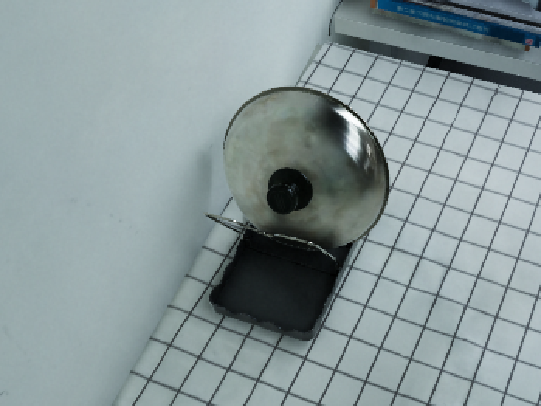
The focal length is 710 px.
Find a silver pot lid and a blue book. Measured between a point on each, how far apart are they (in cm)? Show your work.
Silver pot lid: pixel (338, 197), depth ≈ 82.3 cm
Blue book: pixel (434, 13), depth ≈ 110.6 cm
Difference in the image plane ≈ 35.3 cm
Depth difference = 110.6 - 82.3 = 28.3 cm
Straight-line distance = √(difference in the image plane² + depth difference²) = √(35.3² + 28.3²) = 45.2 cm
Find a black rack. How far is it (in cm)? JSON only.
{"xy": [270, 267], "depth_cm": 91.1}
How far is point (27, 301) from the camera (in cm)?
60.9
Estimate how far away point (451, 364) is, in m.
0.845
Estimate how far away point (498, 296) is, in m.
0.895
